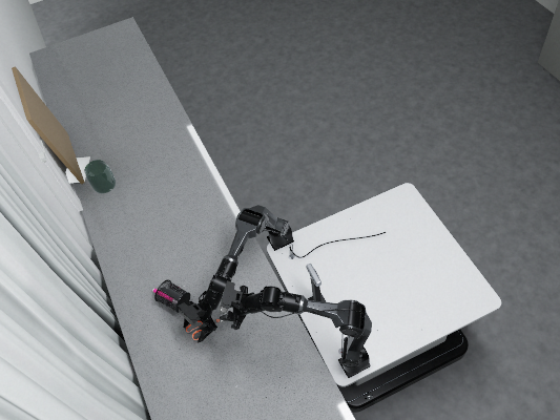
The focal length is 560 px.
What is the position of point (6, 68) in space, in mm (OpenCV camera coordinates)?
(-1103, -571, 2300)

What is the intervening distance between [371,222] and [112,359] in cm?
116.9

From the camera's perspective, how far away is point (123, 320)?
6.978 feet

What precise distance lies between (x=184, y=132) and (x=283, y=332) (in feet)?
3.729

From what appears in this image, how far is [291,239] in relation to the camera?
236.8 cm

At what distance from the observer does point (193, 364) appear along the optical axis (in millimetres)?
1995

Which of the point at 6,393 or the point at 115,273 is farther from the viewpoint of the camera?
the point at 115,273

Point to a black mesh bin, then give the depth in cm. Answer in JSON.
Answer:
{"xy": [177, 293], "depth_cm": 207.4}

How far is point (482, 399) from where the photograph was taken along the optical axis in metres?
2.643

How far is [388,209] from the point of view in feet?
7.937

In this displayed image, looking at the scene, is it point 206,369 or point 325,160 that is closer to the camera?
point 206,369

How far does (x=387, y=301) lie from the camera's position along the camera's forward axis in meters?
2.173

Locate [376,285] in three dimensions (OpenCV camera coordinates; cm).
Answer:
(38.7, 30.0, 221.9)

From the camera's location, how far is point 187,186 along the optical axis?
2479 millimetres

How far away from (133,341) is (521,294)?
2.017 metres

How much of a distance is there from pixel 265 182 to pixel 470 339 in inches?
60.85

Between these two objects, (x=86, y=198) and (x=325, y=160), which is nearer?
(x=86, y=198)

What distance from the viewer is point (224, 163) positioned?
145.26 inches
